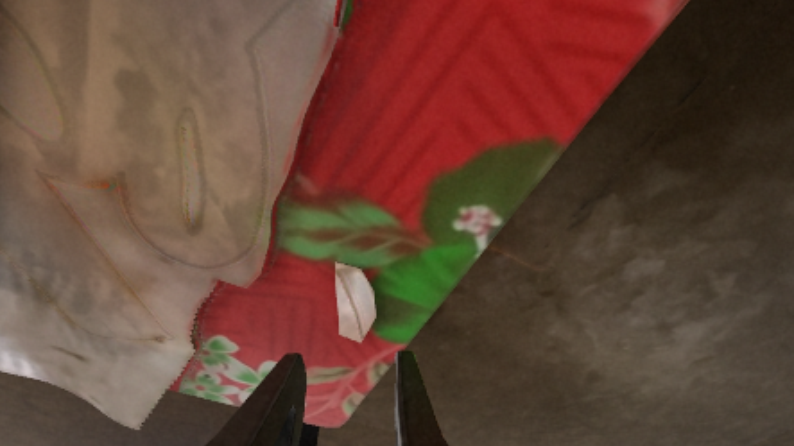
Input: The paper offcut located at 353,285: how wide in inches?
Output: Around 0.6 inches.
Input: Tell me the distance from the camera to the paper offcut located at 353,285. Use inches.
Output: Around 5.0 inches.
